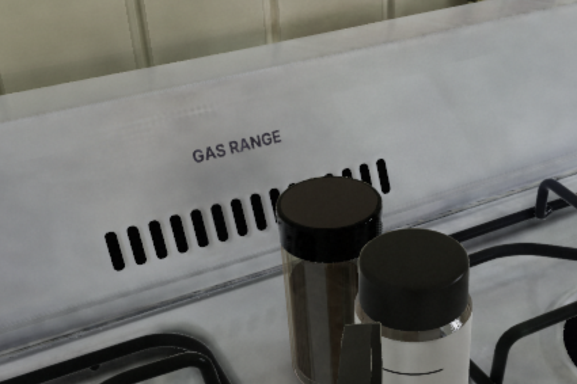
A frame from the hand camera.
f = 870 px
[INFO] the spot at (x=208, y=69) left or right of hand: left
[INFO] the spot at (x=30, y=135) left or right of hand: left
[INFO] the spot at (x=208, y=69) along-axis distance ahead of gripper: 30 centimeters
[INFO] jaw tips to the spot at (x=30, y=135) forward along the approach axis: 25 centimeters
